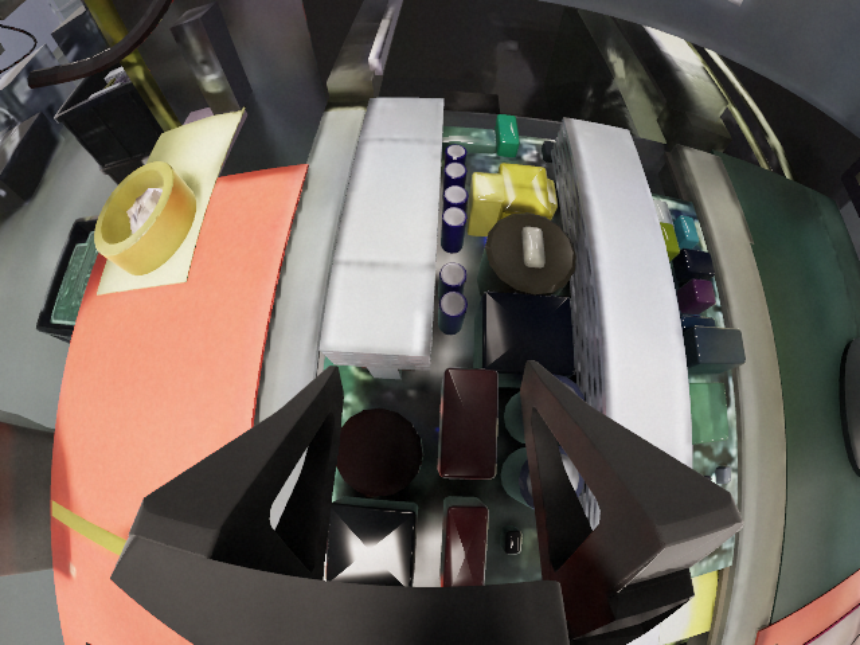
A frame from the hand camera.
[request] With respect to the TCP, which is closer, the pale yellow paper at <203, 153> or the yellow tape roll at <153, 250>? Reply in plain English.
[reply] It's the yellow tape roll.
[request] Is the fingertip distance to the spot at <199, 389> shorter than 4 in? Write 1 for yes and 0 for no.
[reply] 0
[request] The spot at <570, 321>: still ahead of the fingertips after they advance 1 in in the direction they face? Write 1 for yes and 0 for no.
[reply] 1
[request] How much more must the gripper move forward for its fingers to be level with the spot at <694, 200>? Reply in plain English.
[reply] The spot at <694, 200>: 8.8 in.
[request] If the gripper were to line up with the spot at <570, 321>, would it shift left or right? Reply in plain English.
[reply] Right.
[request] What's the lateral misalignment of the spot at <694, 200> relative to the jaws? Reply in plain English.
[reply] 10.2 in right, roughly.
